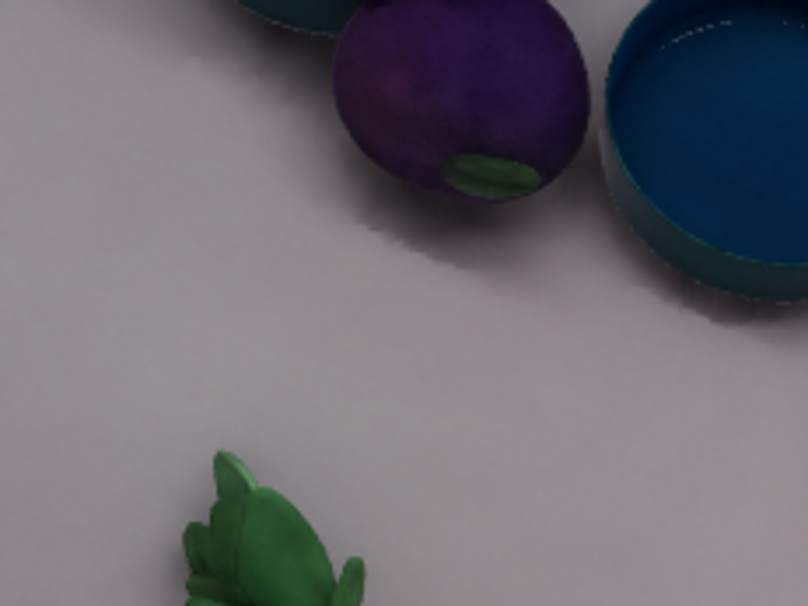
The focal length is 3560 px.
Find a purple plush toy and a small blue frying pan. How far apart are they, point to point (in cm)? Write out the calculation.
Purple plush toy: pixel (480, 113), depth ≈ 108.9 cm
Small blue frying pan: pixel (774, 71), depth ≈ 115.9 cm
Offset across the image ≈ 10.1 cm
Depth offset = 115.9 - 108.9 = 7.0 cm
Distance = sqrt(offset across the image^2 + depth offset^2) = sqrt(10.1^2 + 7.0^2) = 12.3 cm
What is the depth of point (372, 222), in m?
1.131
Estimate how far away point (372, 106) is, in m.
1.098
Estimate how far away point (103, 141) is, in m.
1.140
